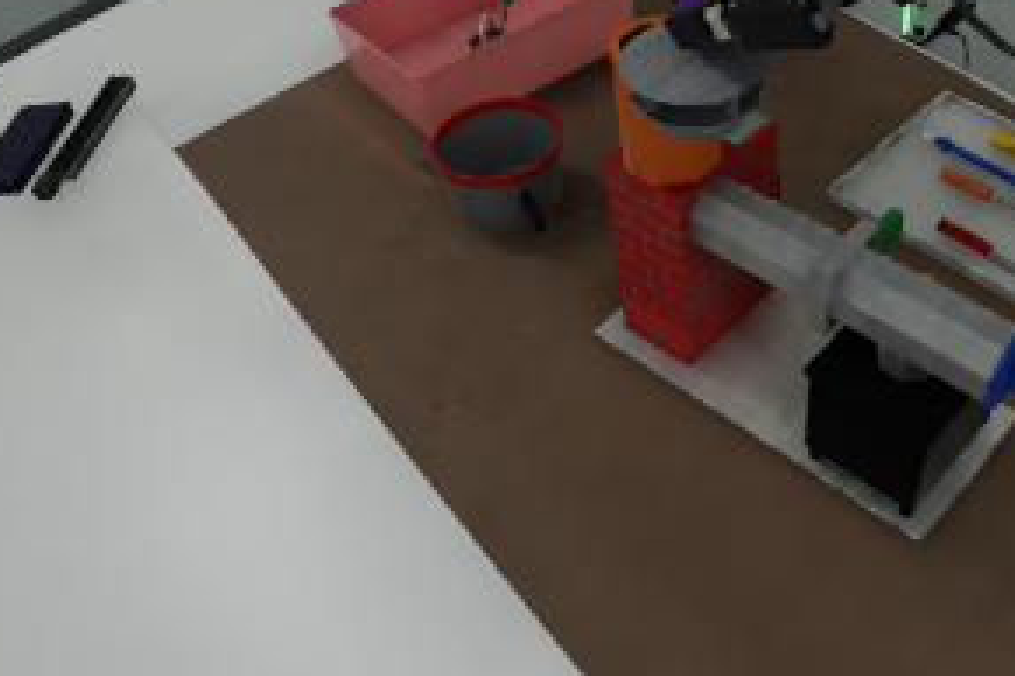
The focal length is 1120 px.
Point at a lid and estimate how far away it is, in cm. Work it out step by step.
Location: (680, 99)
Edge pixels: (619, 72), (758, 99)
Span in pixels = √((758 − 619)² + (99 − 72)²) = 142 px
Physical span ≈ 8.5 cm
Depth = focal length × physical span ÷ span in pixels = 1120 × 8.5 ÷ 142 = 67.0 cm
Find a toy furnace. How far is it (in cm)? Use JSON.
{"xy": [845, 394], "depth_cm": 78.8}
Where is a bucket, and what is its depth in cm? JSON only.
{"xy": [498, 166], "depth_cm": 124.4}
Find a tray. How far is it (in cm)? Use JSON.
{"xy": [918, 183], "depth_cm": 109.3}
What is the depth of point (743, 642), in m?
0.790
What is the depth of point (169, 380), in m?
1.112
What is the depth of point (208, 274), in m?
1.219
